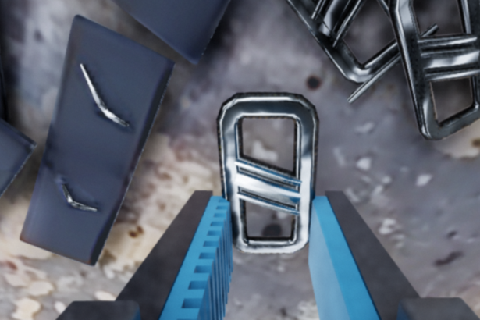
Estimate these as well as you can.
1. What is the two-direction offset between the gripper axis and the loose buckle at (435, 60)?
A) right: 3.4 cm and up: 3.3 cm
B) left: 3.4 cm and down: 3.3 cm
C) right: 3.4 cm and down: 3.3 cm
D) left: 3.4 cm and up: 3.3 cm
A
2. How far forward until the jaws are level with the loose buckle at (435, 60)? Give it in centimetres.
0.7 cm
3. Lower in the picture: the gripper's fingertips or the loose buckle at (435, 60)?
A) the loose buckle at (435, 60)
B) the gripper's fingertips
B
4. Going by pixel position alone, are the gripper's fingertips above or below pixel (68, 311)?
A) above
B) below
A
